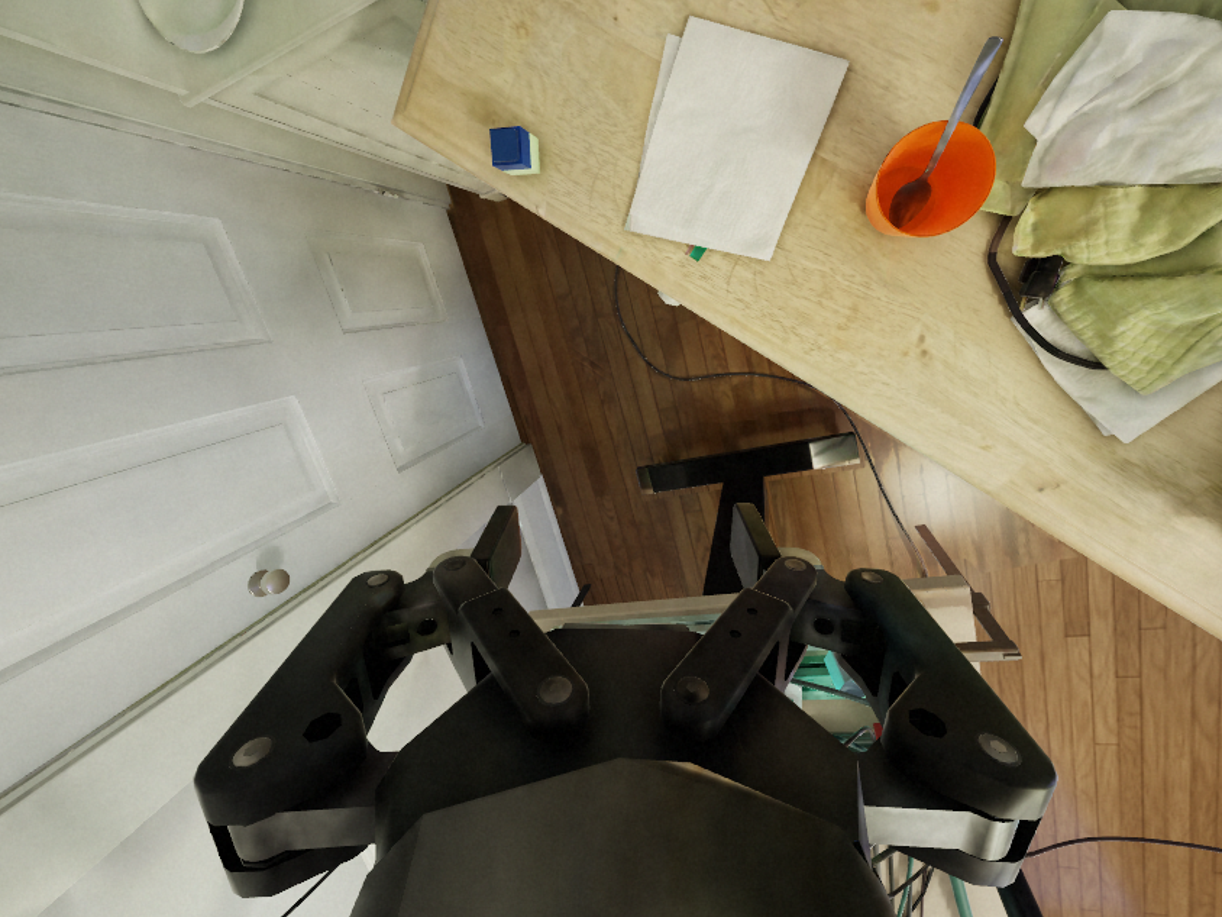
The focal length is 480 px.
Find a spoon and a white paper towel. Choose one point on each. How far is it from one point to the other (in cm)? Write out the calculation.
Spoon: pixel (912, 202), depth ≈ 40.3 cm
White paper towel: pixel (762, 103), depth ≈ 42.5 cm
Gap across the image ≈ 15.6 cm
Depth gap = 42.5 - 40.3 = 2.2 cm
Straight-line distance = sqrt(gap across the image^2 + depth gap^2) = sqrt(15.6^2 + 2.2^2) = 15.8 cm
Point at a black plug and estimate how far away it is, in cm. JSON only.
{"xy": [1034, 274], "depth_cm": 39.7}
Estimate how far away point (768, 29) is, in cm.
41.2
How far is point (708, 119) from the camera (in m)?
0.438
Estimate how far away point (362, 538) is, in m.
0.986
